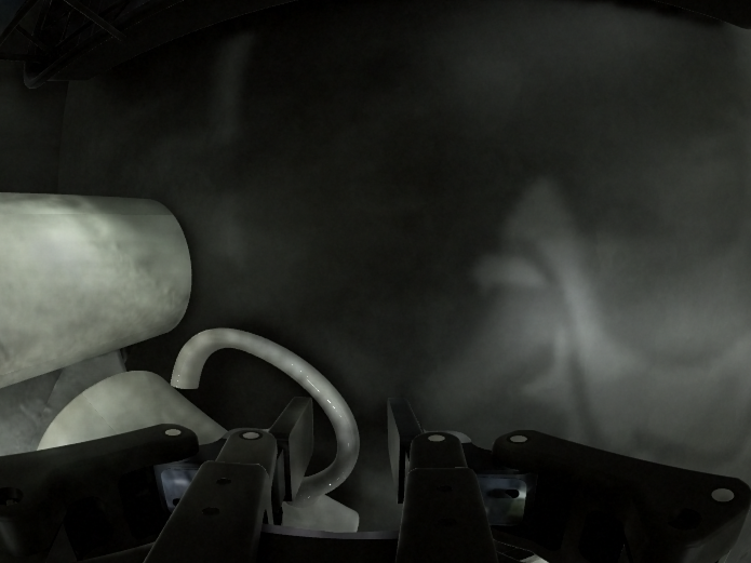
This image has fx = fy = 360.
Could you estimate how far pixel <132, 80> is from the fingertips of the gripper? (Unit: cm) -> About 20 centimeters.
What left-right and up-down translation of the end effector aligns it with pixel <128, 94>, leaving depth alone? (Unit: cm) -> Left: 12 centimeters, then up: 15 centimeters.
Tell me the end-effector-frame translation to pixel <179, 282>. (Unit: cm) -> Left: 7 centimeters, then up: 5 centimeters, then forward: 1 centimeter.
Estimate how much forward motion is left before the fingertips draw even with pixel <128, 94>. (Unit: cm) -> About 2 centimeters.
